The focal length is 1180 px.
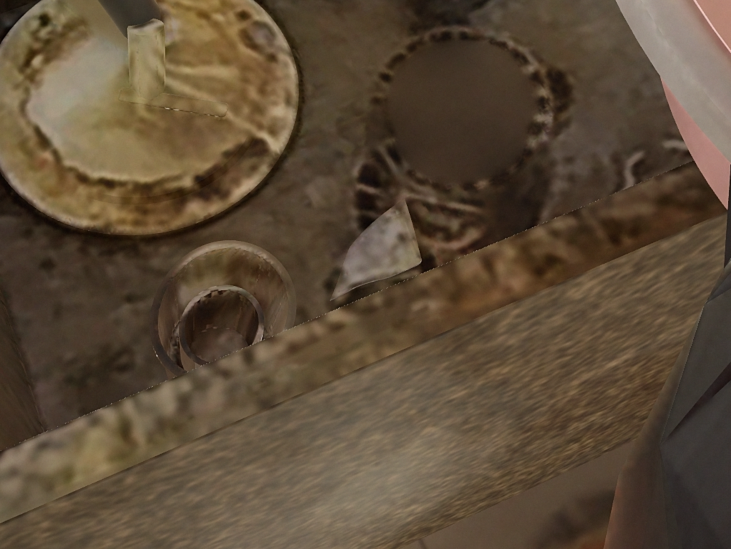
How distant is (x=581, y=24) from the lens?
1.944 ft

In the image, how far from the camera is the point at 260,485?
0.35 meters

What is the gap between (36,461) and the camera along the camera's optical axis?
11.47 inches

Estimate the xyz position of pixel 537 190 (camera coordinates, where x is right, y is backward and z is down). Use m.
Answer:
(0.082, -0.567, -0.040)

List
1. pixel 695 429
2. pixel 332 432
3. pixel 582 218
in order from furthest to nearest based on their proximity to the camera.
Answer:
pixel 332 432 → pixel 582 218 → pixel 695 429

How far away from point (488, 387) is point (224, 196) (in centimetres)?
23.1

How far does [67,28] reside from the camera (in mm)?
581

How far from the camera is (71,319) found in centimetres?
53.5

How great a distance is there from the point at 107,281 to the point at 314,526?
0.18 metres

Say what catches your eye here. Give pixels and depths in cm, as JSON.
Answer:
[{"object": "whitish flat fragment", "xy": [392, 246], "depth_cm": 54.7}]

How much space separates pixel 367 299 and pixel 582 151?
288 mm

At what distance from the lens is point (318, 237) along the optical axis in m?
0.55

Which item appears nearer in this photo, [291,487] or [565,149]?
[291,487]

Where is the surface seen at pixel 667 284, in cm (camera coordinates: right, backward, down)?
(8.8, -34.6, 0.3)

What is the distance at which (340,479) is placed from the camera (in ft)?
1.24

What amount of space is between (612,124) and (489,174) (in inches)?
2.51

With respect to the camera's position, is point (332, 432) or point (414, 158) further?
point (414, 158)

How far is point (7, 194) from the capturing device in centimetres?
56.2
